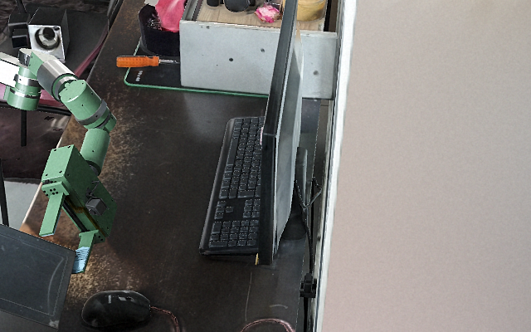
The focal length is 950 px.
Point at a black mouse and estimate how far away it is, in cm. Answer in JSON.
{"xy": [126, 308], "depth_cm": 173.1}
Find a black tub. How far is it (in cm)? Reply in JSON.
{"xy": [168, 46], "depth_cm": 241.2}
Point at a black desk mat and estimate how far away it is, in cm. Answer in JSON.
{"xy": [133, 76], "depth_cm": 236.3}
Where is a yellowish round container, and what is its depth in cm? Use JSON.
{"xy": [303, 12], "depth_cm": 221.6}
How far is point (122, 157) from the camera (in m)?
2.12
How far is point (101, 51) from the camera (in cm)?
245.3
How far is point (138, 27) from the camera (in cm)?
255.0
